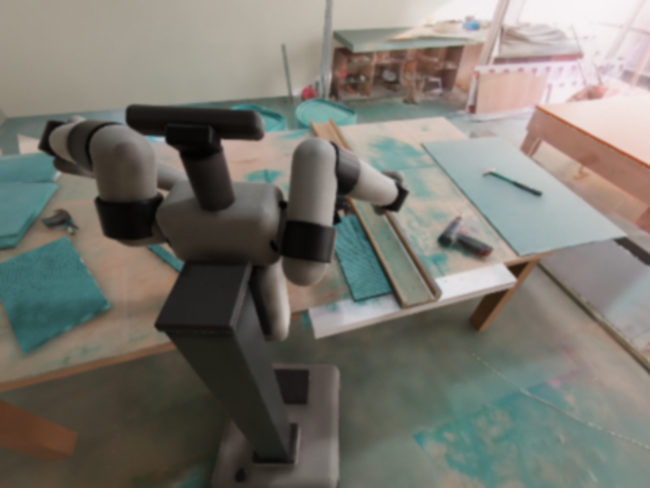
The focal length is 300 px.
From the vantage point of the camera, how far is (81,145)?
0.470 m

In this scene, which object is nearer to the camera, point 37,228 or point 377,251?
point 377,251

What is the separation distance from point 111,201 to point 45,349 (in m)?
0.653

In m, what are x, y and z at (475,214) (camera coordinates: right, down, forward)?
(0.661, -0.127, 1.259)

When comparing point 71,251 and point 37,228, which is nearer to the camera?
point 71,251

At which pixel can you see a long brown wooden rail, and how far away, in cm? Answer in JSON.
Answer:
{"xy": [404, 270], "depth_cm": 102.3}

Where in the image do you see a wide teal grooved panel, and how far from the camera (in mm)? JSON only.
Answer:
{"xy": [37, 301], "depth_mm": 949}

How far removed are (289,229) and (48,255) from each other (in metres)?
1.036

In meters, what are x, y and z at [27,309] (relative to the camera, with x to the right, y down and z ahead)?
(-0.846, 0.188, 0.930)

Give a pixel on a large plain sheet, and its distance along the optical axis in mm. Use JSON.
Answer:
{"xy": [455, 157], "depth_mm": 1567}

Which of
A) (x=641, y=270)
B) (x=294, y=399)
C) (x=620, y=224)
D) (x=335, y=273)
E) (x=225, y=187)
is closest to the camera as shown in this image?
(x=225, y=187)

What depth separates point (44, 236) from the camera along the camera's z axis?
3.824 ft

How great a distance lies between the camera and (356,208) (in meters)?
1.223

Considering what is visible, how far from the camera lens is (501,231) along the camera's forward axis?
1164 mm

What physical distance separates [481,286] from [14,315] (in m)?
1.413

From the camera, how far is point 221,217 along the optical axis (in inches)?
19.43

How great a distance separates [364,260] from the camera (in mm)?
1054

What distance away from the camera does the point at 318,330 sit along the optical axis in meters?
0.888

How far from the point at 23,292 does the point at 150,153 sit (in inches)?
33.12

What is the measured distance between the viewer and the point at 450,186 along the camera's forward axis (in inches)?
55.43
